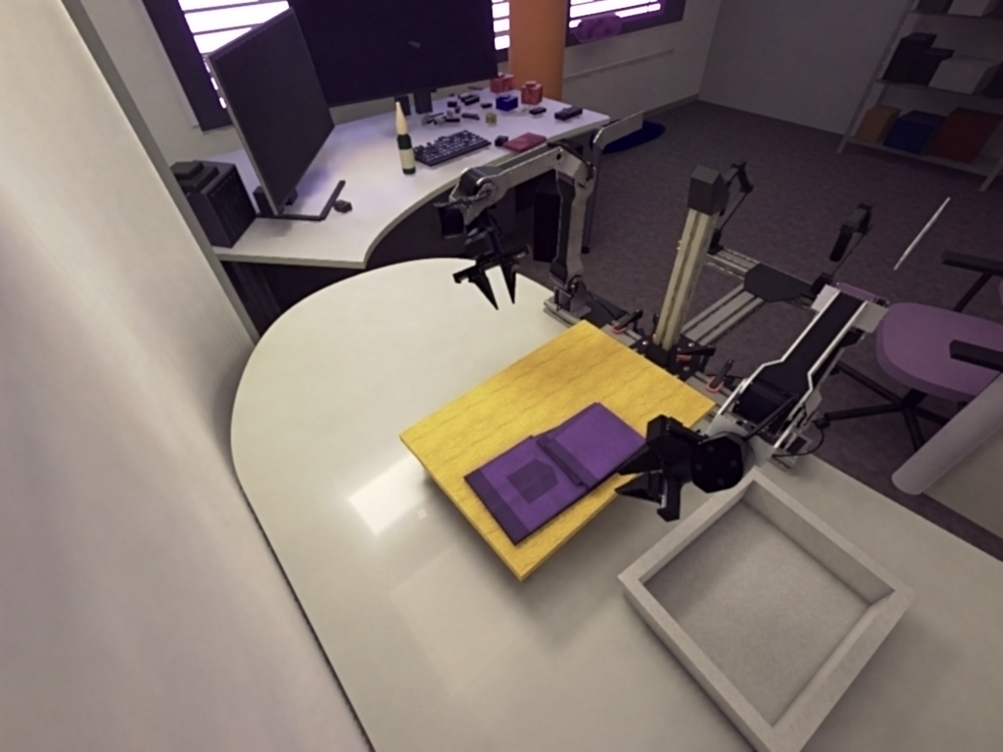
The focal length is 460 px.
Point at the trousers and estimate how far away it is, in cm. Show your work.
Location: (571, 465)
Edge pixels: (538, 434), (582, 498)
Span in pixels = √((582 − 538)² + (498 − 434)²) = 78 px
True span ≈ 14.7 cm
Depth = focal length × true span / span in pixels = 460 × 14.7 / 78 = 86.7 cm
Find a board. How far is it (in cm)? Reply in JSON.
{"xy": [561, 369], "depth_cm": 100.7}
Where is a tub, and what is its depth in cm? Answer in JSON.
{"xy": [747, 607], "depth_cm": 75.1}
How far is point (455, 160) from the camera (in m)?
2.14
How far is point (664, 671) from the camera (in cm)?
69.7
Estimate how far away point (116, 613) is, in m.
0.25
